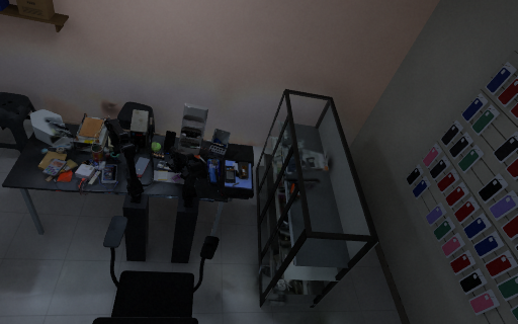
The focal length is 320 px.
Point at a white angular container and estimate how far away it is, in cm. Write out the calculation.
Position in the image: (42, 117)
Edge pixels: (47, 143), (58, 114)
Apparent size = √((58 - 47)² + (143 - 114)²) = 31 px
Physical size ≈ 22.5 cm
Depth = focal length · physical size / apparent size = 320 · 22.5 / 31 = 232.3 cm
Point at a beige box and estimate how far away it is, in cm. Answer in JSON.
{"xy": [136, 125], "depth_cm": 234.6}
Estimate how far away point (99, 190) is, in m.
2.097
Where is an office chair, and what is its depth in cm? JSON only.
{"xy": [163, 295], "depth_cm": 201.9}
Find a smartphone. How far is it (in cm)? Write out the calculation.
Position in the image: (51, 169)
Edge pixels: (48, 175), (62, 160)
Apparent size = √((62 - 48)² + (175 - 160)²) = 21 px
Physical size ≈ 13.3 cm
Depth = focal length · physical size / apparent size = 320 · 13.3 / 21 = 202.7 cm
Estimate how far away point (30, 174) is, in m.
2.054
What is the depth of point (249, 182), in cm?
239.1
